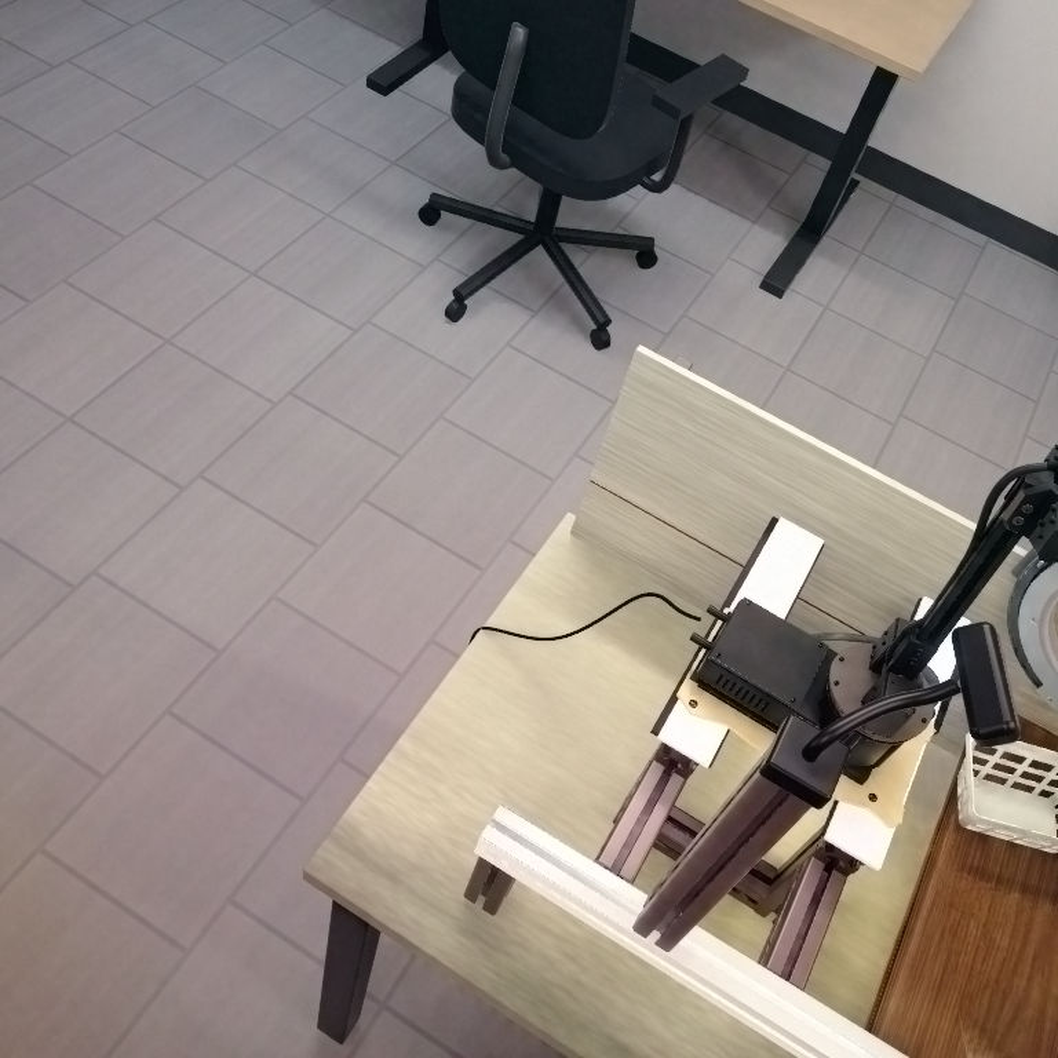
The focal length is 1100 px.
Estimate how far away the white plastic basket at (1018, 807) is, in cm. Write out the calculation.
Actual size ≈ 10.2 cm
Edge pixels: (1003, 838), (1021, 742)
Apparent size = √((1021 - 1003)² + (838 - 742)²) = 98 px
Distance = focal length · actual size / apparent size = 1100 · 10.2 / 98 = 114.5 cm
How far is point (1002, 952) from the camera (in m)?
1.073
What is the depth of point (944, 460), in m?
2.741
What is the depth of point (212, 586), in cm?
215.2
